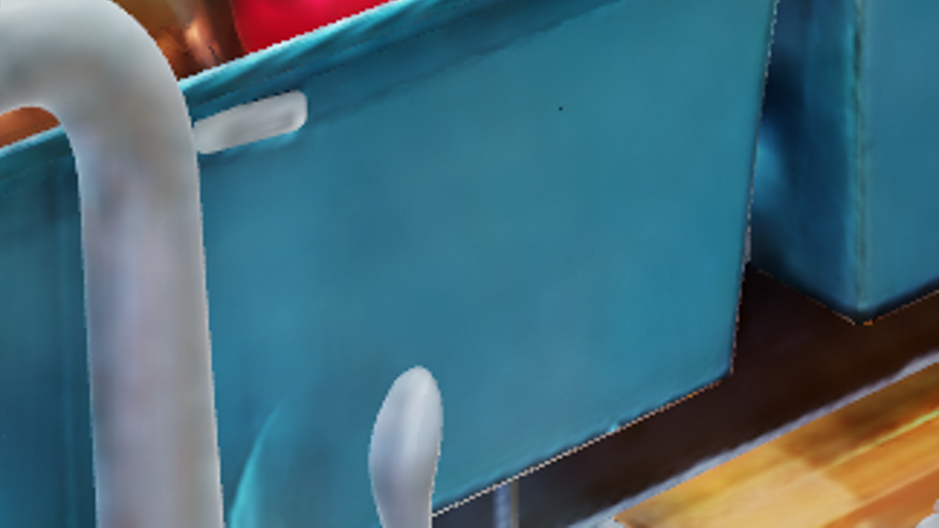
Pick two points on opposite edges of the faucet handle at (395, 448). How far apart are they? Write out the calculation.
Physical span ≈ 1.3 cm
Endpoints: (370, 448), (439, 448)
Span in the image = 439 − 370 = 69 px
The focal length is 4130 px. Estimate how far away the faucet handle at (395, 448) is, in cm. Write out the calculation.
Distance = focal length × physical span / span in the image = 4130 × 1.3 / 69 = 77.8 cm
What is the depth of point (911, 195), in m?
0.848
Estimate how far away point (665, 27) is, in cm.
78.0
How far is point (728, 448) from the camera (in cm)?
89.8
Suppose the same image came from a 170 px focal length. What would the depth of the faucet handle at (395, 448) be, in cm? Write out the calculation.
Distance = focal length × physical span / span in the image = 170 × 1.3 / 69 = 3.2 cm
